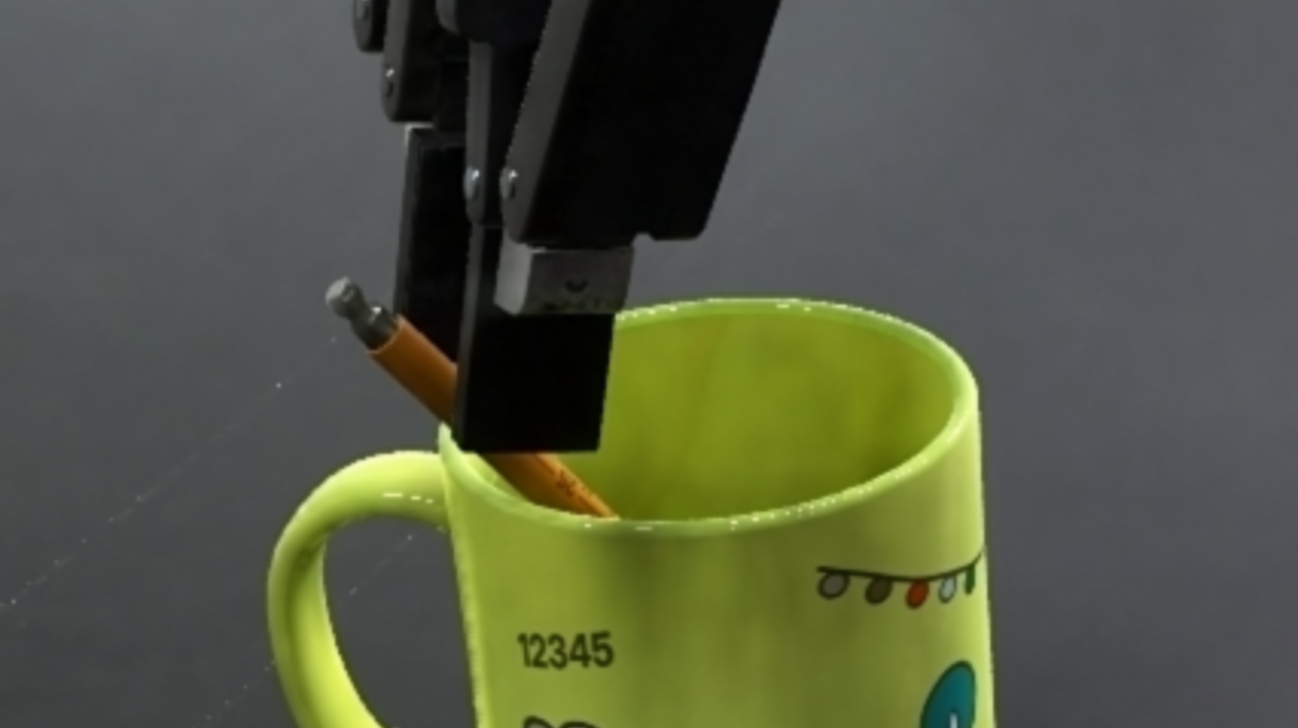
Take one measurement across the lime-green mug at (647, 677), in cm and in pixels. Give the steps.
Actual span ≈ 12.2 cm
Opposite edges: (287, 697), (989, 659)
Span in pixels = √((989 - 287)² + (697 - 659)²) = 703 px
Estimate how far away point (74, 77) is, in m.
1.17
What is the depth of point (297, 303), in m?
1.02
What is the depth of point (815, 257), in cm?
100.3
